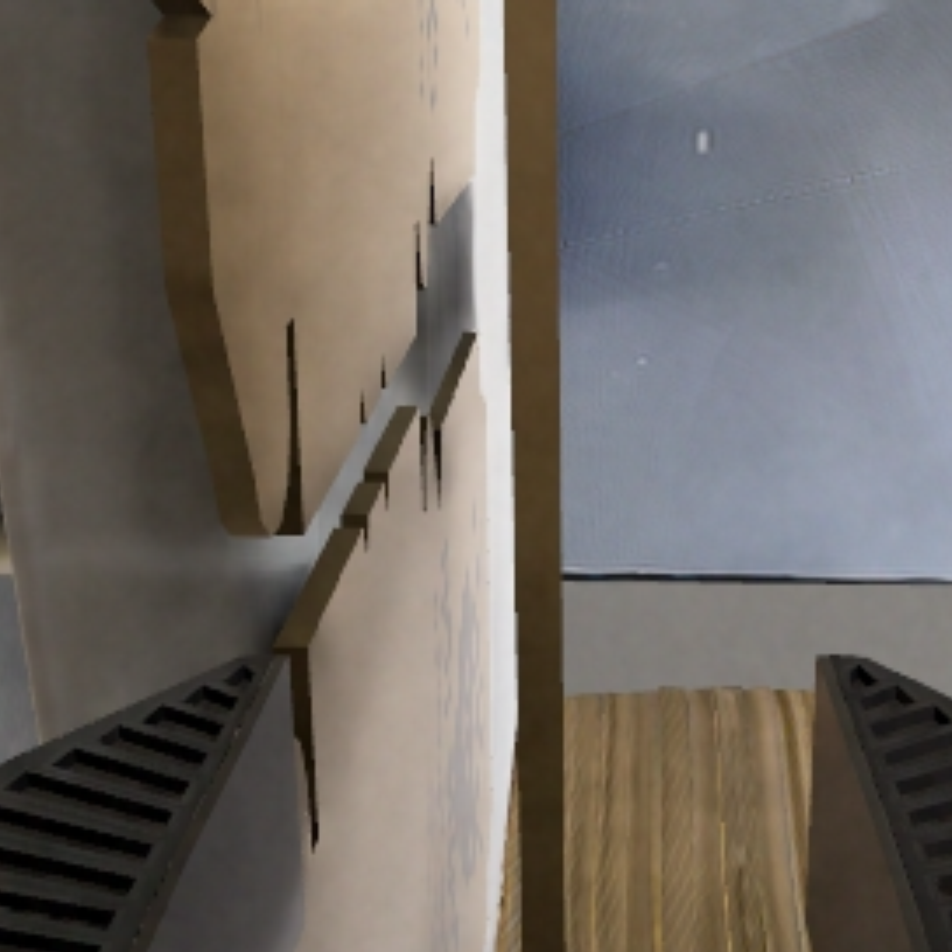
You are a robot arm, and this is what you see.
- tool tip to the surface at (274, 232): 3 in
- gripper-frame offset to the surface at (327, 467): 1 in left, 0 in up and 3 in forward
